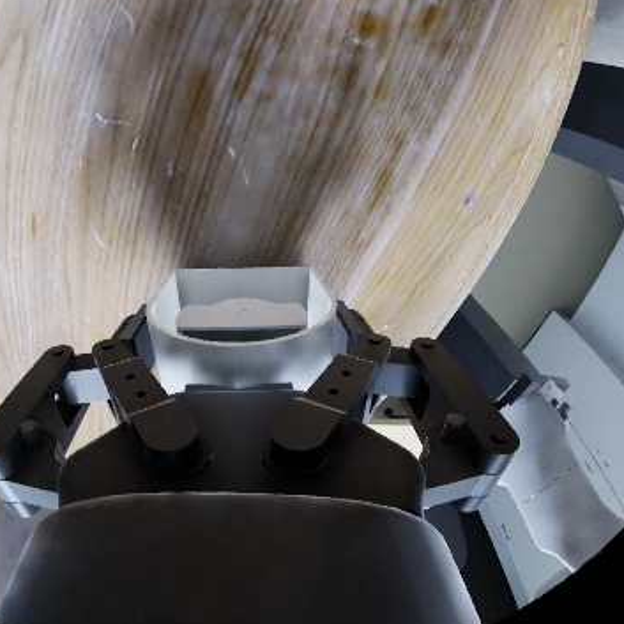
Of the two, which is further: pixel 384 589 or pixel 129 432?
pixel 129 432

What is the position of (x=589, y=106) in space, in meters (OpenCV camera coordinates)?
(0.450, -0.283, 0.317)

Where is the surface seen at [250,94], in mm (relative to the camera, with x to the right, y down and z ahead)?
(-29, -111, 141)

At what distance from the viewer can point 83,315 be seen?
0.643 feet

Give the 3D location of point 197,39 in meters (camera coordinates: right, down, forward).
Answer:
(-0.052, -0.133, 0.116)

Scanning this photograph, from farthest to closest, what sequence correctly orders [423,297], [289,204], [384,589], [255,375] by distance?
[423,297] → [289,204] → [255,375] → [384,589]

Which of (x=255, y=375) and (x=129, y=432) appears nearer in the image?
(x=129, y=432)

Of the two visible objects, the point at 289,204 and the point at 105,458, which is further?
the point at 289,204

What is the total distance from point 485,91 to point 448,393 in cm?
19.8

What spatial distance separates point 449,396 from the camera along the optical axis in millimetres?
87

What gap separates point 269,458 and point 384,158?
0.176m

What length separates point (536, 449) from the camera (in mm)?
373

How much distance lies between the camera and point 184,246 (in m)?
0.185

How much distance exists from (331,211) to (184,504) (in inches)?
7.32

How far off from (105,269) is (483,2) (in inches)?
12.07

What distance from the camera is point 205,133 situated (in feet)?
0.486

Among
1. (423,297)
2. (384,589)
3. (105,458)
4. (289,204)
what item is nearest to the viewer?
(384,589)

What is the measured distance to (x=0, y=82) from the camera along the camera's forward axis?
0.089 metres

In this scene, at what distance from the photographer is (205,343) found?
0.326ft

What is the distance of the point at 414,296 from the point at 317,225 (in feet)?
0.346

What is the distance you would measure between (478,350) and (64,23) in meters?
0.603

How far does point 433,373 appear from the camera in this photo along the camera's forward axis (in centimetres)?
9.7

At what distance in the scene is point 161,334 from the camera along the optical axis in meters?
0.105
